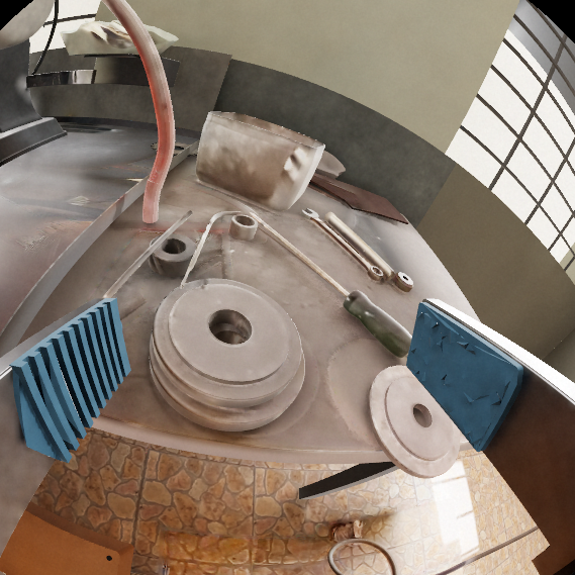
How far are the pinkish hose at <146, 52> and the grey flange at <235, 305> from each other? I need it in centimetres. about 24.6 cm
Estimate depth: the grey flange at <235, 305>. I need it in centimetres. about 18.1 cm
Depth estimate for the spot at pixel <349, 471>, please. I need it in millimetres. about 535 mm
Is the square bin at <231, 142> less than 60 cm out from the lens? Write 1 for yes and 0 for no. 1
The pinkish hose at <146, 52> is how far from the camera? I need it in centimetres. about 15.8 cm
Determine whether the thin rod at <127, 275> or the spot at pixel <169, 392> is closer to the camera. the spot at pixel <169, 392>
